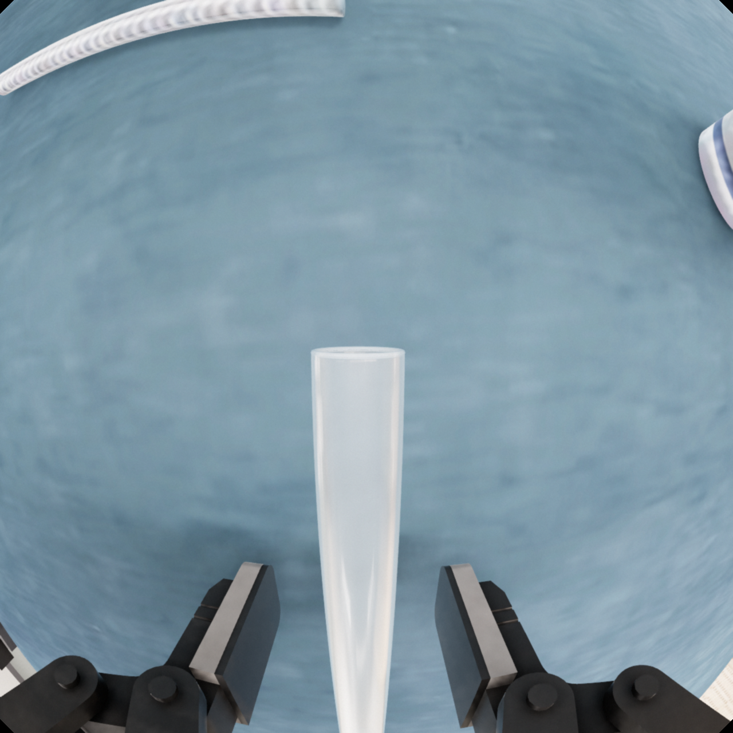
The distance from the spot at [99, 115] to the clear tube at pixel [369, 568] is 17.3 cm.
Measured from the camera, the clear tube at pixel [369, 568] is 7.5 cm away.
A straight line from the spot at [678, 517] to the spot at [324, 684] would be 16.9 cm long.
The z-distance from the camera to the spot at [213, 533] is 9.7 cm.
